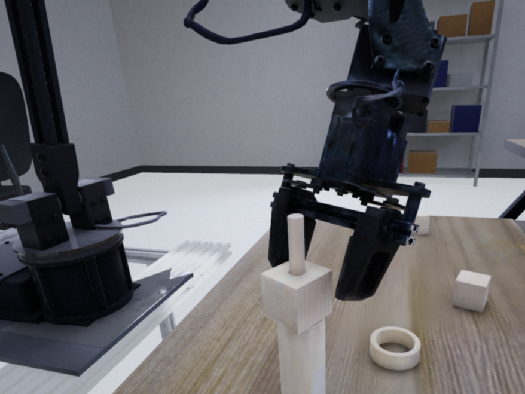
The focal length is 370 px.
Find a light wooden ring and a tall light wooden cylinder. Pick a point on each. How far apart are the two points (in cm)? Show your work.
Light wooden ring: at (393, 335), depth: about 33.3 cm
Tall light wooden cylinder: at (298, 352), depth: about 21.5 cm
Difference across the image: about 9.0 cm
Depth difference = 33.3 - 21.5 = 11.8 cm
Straight-line distance = sqrt(difference across the image^2 + depth difference^2) = sqrt(9.0^2 + 11.8^2) = 14.8 cm
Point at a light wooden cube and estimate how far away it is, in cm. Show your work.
Pixel: (296, 307)
Edge pixels: (262, 297), (332, 297)
Size in the image = 332 - 262 = 70 px
Actual size: about 4.1 cm
Depth = focal length * actual size / size in the image = 370 * 4.1 / 70 = 21.7 cm
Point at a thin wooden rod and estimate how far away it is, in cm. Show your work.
Pixel: (296, 227)
Edge pixels: (295, 213), (298, 276)
Size in the image = sqrt((298 - 295)^2 + (276 - 213)^2) = 63 px
Actual size: about 3.6 cm
Depth = focal length * actual size / size in the image = 370 * 3.6 / 63 = 21.1 cm
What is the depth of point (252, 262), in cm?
51.1
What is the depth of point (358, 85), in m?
0.188
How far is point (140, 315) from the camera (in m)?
0.375
